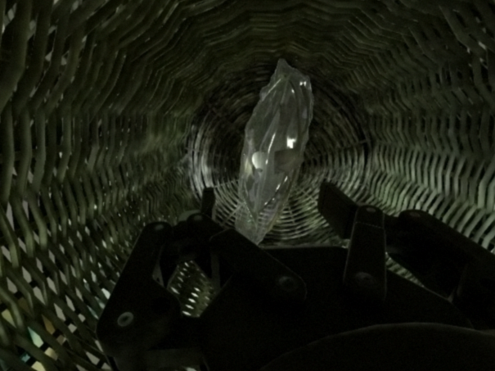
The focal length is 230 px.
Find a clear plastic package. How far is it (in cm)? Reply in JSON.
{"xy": [263, 180], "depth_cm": 18.9}
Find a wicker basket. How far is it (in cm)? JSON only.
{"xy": [180, 54], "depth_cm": 12.1}
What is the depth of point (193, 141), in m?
0.225
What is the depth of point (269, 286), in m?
0.072
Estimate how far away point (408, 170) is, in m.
0.180
